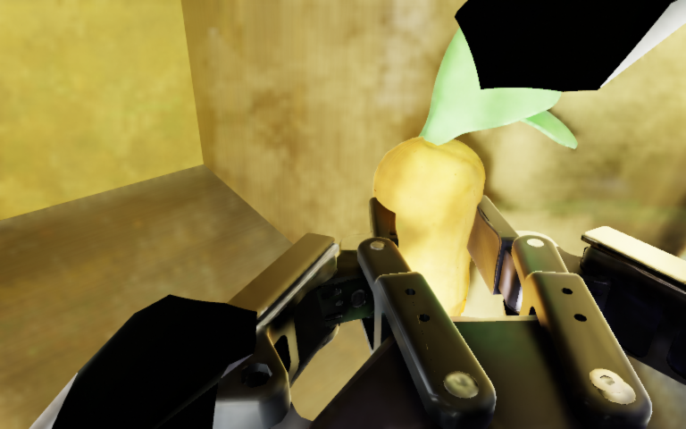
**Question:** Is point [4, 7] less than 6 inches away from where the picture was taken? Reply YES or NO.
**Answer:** NO

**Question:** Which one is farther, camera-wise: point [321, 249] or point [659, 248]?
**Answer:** point [659, 248]

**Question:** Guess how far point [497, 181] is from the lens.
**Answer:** 6.9 inches

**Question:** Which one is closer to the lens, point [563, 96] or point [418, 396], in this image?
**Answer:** point [418, 396]

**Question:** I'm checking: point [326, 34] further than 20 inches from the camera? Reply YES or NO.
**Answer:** NO

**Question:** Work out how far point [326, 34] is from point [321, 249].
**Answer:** 6.0 inches

